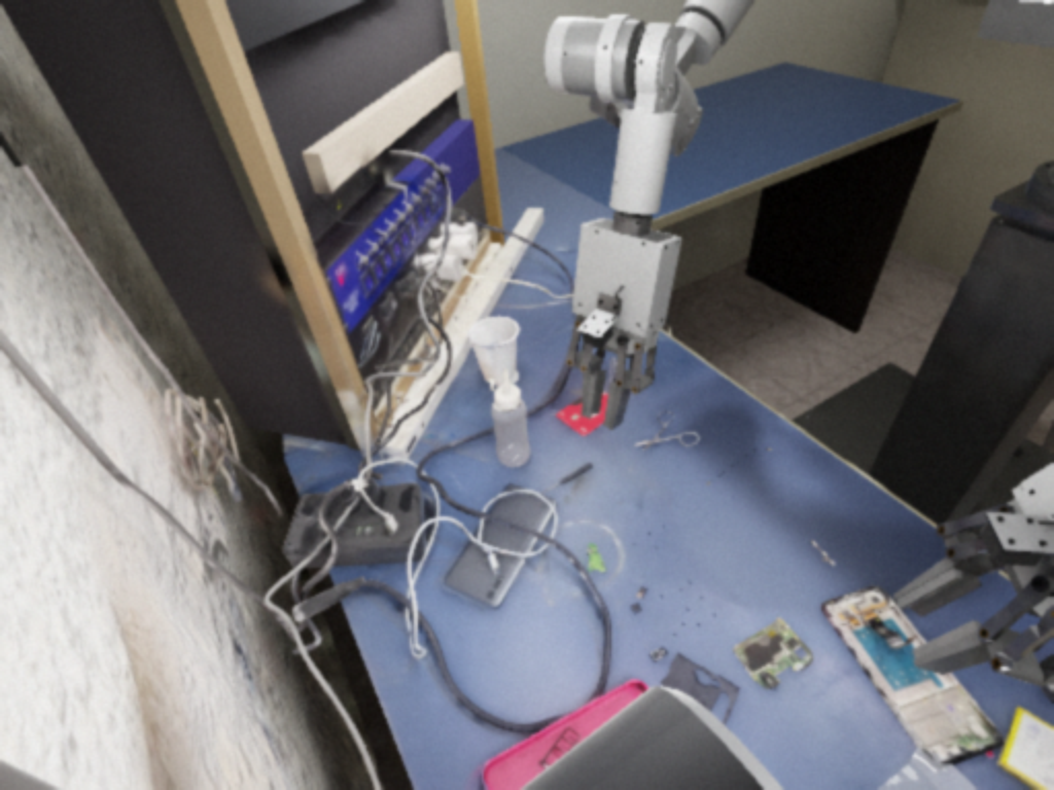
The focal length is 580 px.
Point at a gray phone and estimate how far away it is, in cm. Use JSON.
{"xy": [480, 581], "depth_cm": 63.9}
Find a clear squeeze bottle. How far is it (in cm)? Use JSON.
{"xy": [507, 422], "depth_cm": 70.2}
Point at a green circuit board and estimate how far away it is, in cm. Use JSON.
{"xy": [764, 665], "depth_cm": 55.4}
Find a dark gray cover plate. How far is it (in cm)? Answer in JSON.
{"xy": [684, 667], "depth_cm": 56.0}
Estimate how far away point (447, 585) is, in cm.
64.0
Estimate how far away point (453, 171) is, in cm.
93.6
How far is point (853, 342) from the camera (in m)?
2.115
